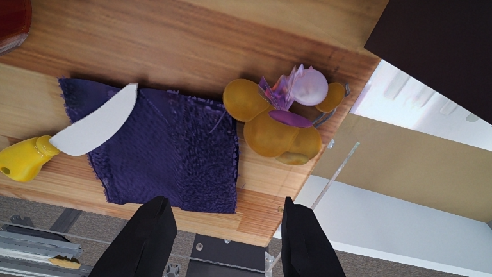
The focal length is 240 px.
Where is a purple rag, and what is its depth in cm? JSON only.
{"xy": [195, 172], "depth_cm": 16.3}
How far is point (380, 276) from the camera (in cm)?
134.4
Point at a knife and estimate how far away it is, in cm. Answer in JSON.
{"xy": [85, 129], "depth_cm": 15.2}
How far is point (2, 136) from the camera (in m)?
0.172
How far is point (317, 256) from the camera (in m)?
0.084
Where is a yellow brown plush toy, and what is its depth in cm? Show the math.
Position in the image: (278, 133)
Opposite edges: (258, 155), (297, 69)
Size in pixels = sqrt((297 - 258)^2 + (155 - 69)^2) = 94 px
Actual size ≈ 5.0 cm
Distance from the camera = focal length * actual size / size in pixels = 240 * 5.0 / 94 = 12.8 cm
